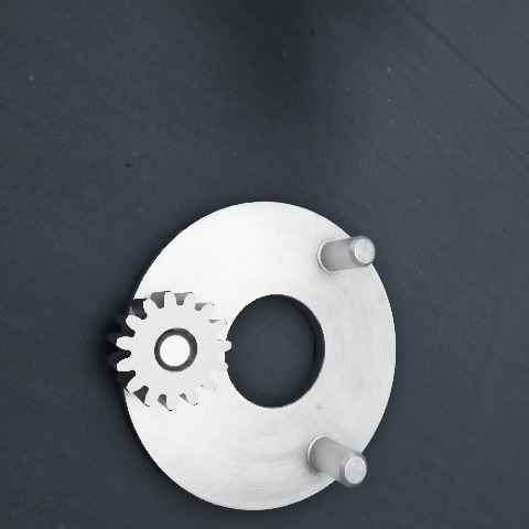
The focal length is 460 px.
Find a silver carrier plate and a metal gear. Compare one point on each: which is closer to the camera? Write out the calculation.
Silver carrier plate: pixel (267, 239), depth ≈ 21.3 cm
Metal gear: pixel (165, 312), depth ≈ 16.4 cm
Comparison: 16.4 < 21.3
Closer to the camera: metal gear
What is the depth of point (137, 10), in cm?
20.4
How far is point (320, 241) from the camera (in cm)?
22.5
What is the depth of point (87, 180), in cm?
18.9
